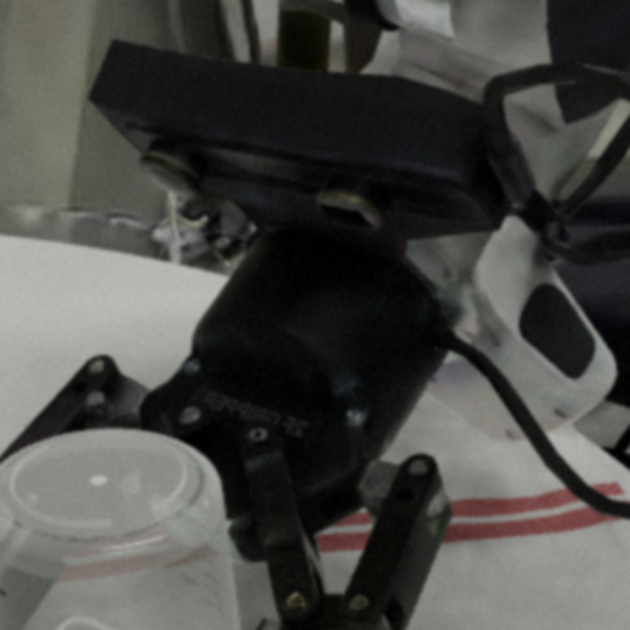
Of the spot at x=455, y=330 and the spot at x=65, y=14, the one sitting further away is the spot at x=65, y=14.
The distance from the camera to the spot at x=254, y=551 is forty-eight centimetres.
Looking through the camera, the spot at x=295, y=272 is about forty-nine centimetres away.
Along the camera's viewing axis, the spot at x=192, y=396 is fifty-one centimetres out.
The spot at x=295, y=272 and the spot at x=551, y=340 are nine centimetres apart.
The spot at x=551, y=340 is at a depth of fifty-two centimetres.
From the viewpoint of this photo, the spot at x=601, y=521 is fifty-seven centimetres away.
